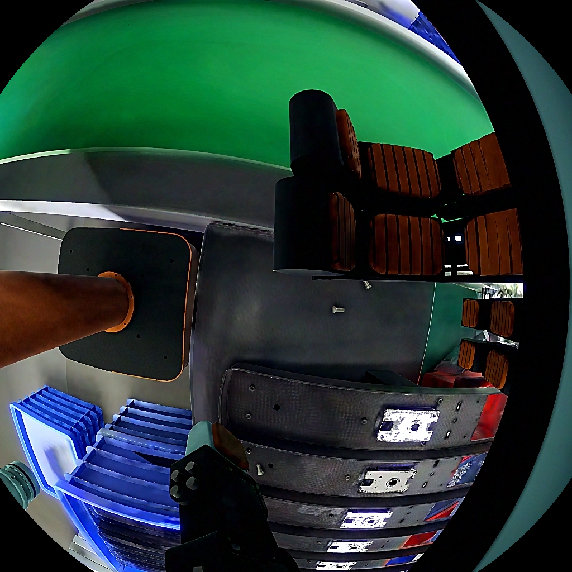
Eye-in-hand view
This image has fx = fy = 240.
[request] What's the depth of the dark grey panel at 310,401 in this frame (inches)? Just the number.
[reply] 7.5
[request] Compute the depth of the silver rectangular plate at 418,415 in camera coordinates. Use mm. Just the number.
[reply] 166
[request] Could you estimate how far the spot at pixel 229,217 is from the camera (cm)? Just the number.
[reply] 18.1
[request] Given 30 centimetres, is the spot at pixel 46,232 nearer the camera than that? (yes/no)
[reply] No
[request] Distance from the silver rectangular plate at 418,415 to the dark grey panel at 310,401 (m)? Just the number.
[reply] 0.100
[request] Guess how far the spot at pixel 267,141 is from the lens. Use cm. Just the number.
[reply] 22.0
